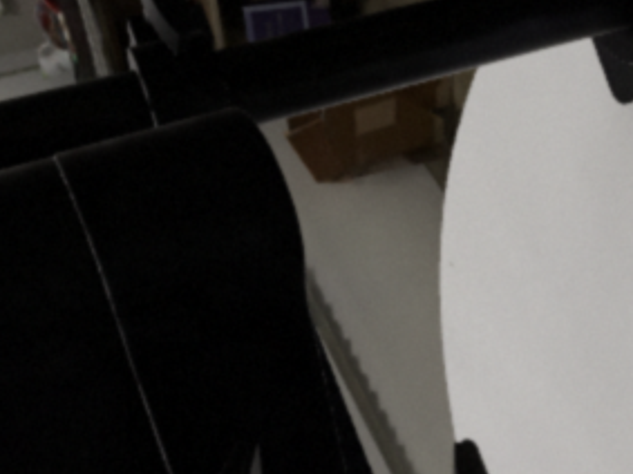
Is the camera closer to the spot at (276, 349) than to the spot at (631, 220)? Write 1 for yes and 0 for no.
1

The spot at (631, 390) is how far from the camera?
About 44.1 cm

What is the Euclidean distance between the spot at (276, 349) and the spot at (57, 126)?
About 18.0 cm

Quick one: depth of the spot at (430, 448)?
About 182.6 cm

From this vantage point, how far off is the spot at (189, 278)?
About 11.2 cm

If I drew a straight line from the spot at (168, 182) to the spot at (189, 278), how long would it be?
About 1.2 cm

